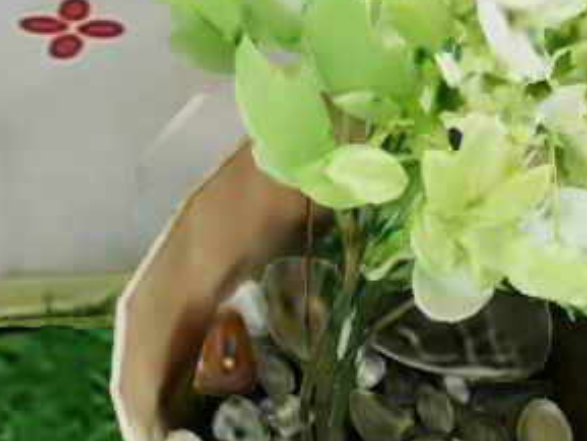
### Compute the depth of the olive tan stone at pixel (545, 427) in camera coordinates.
772 millimeters

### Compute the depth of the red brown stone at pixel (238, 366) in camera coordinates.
777 millimeters

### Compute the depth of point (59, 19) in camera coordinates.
820 millimeters

